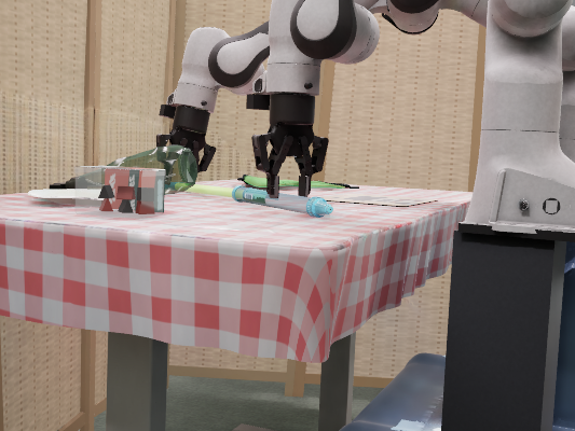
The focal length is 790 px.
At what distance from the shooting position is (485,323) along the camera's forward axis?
113.8 centimetres

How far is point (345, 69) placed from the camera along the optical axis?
8.314 feet

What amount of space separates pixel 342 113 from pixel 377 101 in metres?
0.117

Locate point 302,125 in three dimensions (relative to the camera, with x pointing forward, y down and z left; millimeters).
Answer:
(1306, -149, -25)

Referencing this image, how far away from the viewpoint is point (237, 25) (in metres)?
2.531

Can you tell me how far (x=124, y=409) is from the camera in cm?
119.4

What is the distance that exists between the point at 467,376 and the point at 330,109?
1513 mm

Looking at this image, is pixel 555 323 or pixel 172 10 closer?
pixel 555 323

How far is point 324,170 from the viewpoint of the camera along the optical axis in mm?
2572

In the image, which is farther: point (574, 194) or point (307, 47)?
point (307, 47)

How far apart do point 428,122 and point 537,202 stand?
1.488 m

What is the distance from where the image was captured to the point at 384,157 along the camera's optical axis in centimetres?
257.1

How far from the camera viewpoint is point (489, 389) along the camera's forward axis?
3.745ft

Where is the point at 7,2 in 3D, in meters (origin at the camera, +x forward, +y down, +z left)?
(1.749, -0.473, 0.623)

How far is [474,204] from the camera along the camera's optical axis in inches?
45.93

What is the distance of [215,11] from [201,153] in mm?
458

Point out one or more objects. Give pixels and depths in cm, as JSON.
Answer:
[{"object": "box", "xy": [110, 191], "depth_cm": 110.1}, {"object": "white round plate", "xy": [56, 193], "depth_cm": 136.5}]

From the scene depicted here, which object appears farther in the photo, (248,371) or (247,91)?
(248,371)
